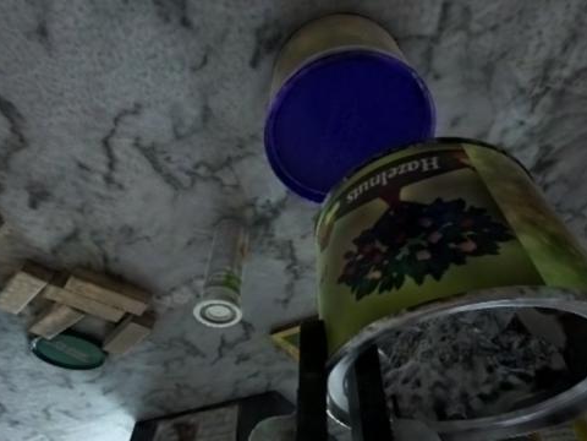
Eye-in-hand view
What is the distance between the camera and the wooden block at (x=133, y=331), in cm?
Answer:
41.1cm
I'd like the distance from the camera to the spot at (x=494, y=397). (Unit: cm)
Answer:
13.0cm
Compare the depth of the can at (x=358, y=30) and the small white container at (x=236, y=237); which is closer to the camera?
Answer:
The can
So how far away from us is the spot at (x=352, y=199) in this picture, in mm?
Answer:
121mm
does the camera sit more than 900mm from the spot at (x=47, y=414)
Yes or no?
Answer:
No
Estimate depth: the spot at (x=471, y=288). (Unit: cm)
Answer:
7.9cm
